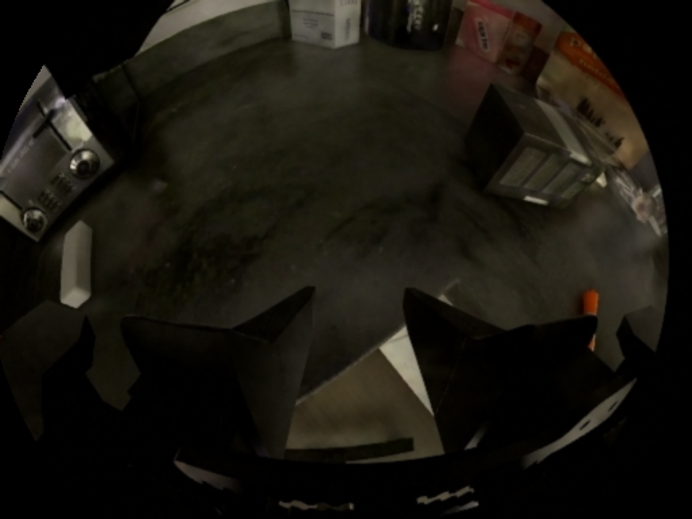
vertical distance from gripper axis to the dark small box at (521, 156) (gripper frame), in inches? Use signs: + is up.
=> 3.3
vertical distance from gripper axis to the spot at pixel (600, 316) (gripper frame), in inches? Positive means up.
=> -2.5
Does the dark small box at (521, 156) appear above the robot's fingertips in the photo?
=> yes
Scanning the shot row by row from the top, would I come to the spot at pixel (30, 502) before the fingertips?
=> no
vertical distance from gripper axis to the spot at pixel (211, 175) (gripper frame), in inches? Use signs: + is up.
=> 2.4
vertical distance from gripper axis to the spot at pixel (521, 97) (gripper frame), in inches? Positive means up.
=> 5.9
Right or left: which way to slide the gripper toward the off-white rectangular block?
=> left
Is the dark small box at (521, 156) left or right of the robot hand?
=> right
